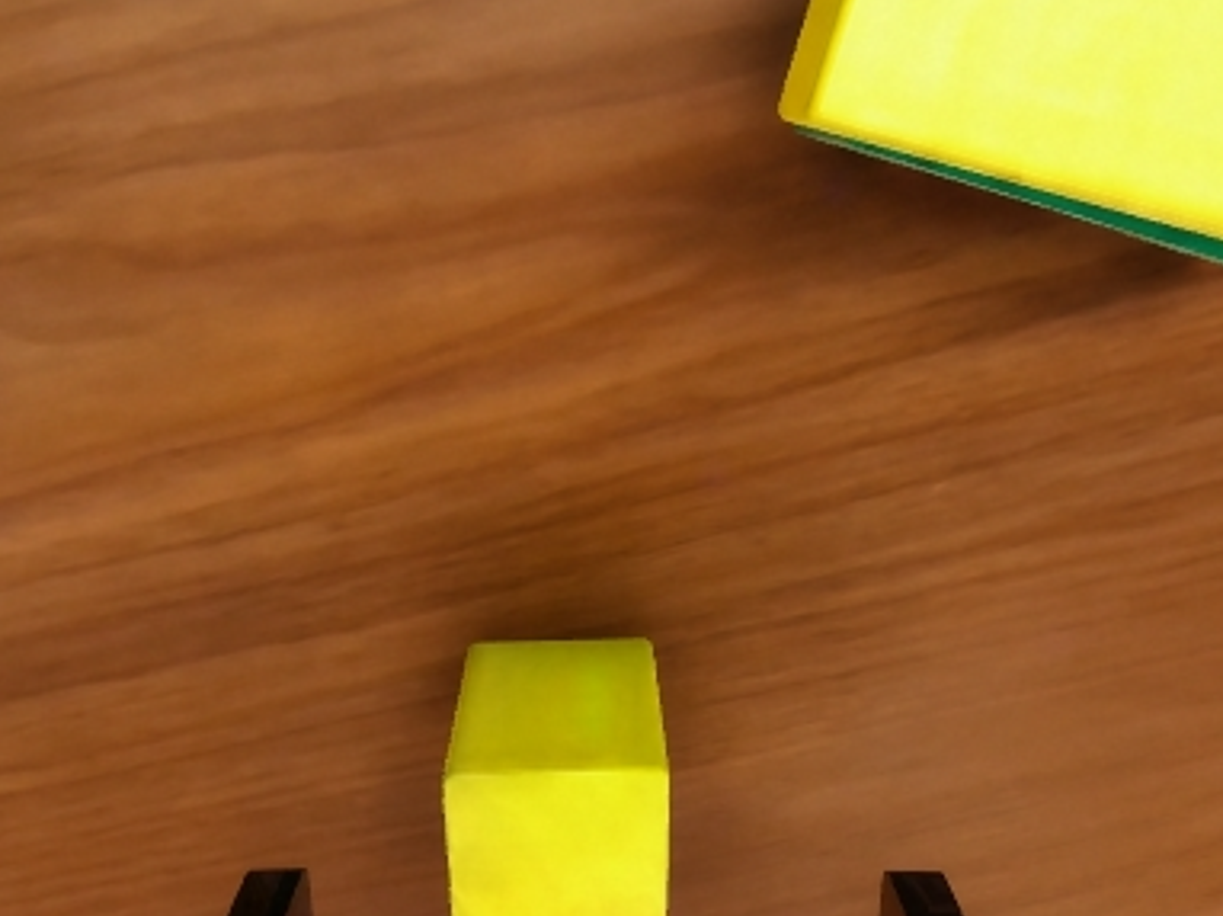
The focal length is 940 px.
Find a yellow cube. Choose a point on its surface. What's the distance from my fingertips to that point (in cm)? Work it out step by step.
Where the fingertips would meet: at (593, 873), depth ≈ 12.9 cm
Yellow cube: at (555, 872), depth ≈ 12.3 cm
Forward = object depth - fingertip depth = 12.3 - 12.9 = -0.6 cm
Right of the fingertips ≈ -0.5 cm
Down from the fingertips ≈ -0.3 cm
Distance = √(forward² + right² + down²) = √((-0.6)² + (-0.5)² + (-0.3)²) = 0.8 cm
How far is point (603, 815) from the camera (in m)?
0.121
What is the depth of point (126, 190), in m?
0.127
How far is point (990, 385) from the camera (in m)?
0.135
